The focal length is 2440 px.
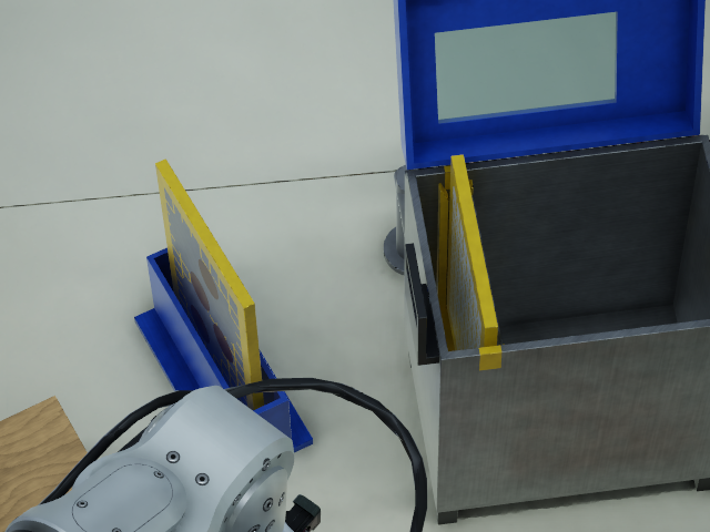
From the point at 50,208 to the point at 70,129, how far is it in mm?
55

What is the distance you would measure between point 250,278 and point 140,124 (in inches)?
4.85

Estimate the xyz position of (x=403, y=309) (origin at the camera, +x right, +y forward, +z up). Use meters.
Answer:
(0.026, 1.311, -0.024)

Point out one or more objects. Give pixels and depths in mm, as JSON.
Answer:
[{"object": "yellow-framed panel", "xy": [467, 303], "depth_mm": 1152}, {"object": "blue open-top container", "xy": [192, 355], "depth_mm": 1261}]

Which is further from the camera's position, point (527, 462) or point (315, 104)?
point (315, 104)

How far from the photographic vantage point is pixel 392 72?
1.400 m

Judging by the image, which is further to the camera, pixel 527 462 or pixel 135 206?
pixel 135 206

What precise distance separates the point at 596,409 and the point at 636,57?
168 millimetres

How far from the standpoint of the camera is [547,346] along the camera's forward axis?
1103 mm

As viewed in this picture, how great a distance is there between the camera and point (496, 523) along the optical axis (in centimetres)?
124.0

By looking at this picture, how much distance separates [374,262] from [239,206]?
8.4cm

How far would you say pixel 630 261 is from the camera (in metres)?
1.244

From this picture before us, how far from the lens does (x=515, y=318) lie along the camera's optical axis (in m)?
1.276

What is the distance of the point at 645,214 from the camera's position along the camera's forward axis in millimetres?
1210

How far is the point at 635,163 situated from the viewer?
3.844 ft

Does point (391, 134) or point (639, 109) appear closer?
point (639, 109)

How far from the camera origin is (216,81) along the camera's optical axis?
4.587ft

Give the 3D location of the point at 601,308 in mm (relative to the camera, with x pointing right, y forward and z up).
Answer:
(130, 1280, -22)
